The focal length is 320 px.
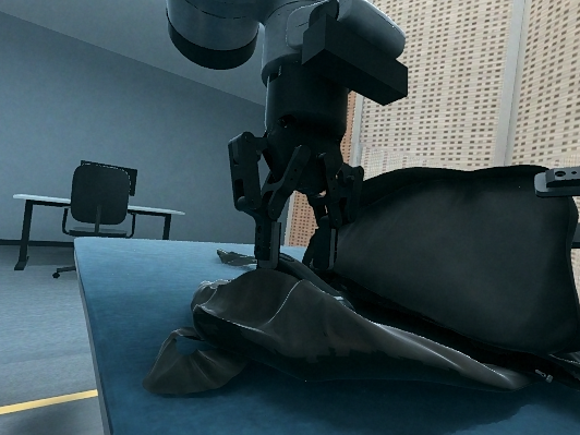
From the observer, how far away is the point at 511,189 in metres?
0.28

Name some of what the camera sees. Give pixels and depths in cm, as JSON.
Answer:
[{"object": "backpack", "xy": [451, 245], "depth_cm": 28.6}]

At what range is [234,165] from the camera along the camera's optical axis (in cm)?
25.5

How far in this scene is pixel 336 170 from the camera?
296 mm

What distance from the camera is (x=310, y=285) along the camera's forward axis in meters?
0.19

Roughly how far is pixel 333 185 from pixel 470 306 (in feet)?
0.49

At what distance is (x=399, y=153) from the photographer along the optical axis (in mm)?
1007

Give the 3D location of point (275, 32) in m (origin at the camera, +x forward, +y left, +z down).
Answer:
(0.269, 0.012, -0.156)

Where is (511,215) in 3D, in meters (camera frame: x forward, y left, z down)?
(0.262, -0.192, -0.002)

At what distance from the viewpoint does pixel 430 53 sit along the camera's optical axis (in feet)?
3.20

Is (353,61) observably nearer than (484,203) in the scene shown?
Yes

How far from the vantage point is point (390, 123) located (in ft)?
3.39

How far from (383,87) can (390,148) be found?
32.75 inches

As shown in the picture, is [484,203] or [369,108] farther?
[369,108]

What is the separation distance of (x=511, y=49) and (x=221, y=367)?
107.3 cm

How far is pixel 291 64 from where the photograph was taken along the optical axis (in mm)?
263

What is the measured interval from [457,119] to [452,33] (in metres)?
0.27

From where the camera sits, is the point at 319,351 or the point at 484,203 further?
the point at 484,203
